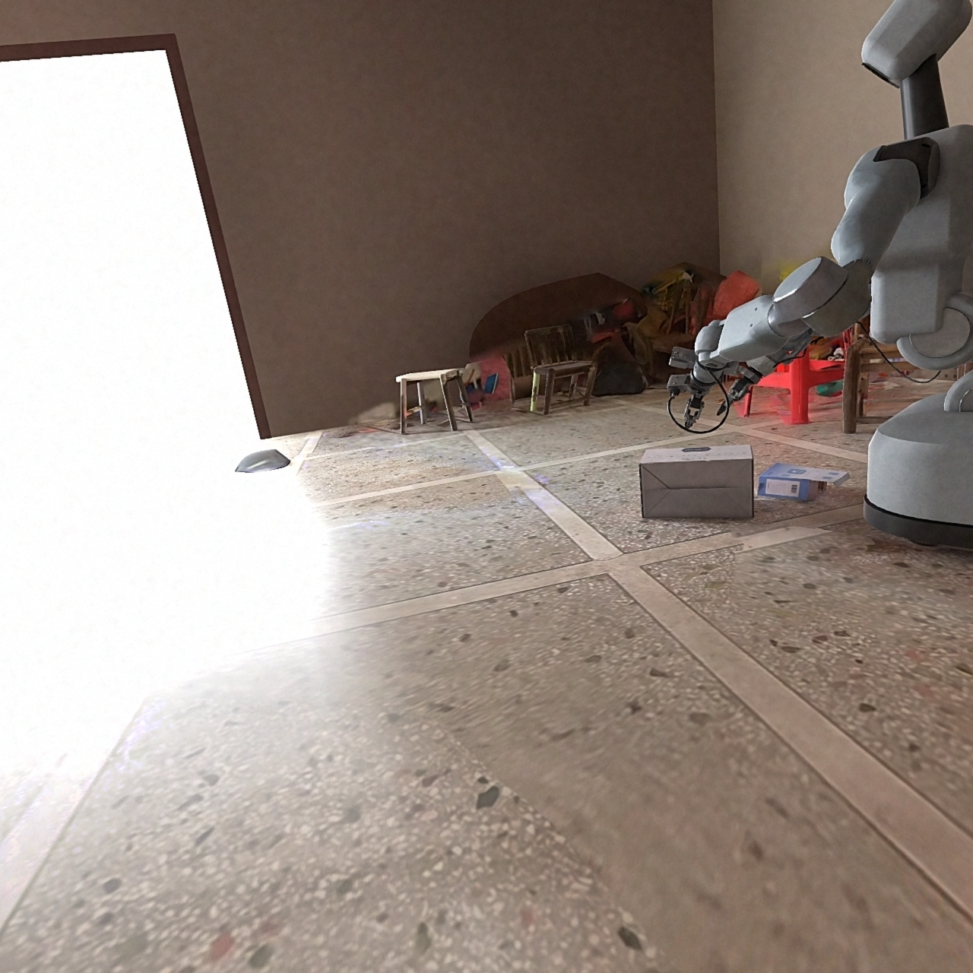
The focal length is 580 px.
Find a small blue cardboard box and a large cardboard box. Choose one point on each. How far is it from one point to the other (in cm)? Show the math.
Small blue cardboard box: pixel (806, 487), depth ≈ 154.0 cm
Large cardboard box: pixel (720, 479), depth ≈ 149.2 cm
Gap across the image ≈ 25.1 cm
Depth gap = 154.0 − 149.2 = 4.8 cm
Distance = √(gap across the image² + depth gap²) = √(25.1² + 4.8²) = 25.6 cm
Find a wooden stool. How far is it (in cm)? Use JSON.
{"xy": [453, 375], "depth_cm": 345.0}
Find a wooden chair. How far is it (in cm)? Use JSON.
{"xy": [851, 404], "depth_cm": 212.3}
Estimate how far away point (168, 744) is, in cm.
91.6
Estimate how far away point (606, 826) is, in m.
0.66
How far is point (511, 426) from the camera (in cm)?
331.5
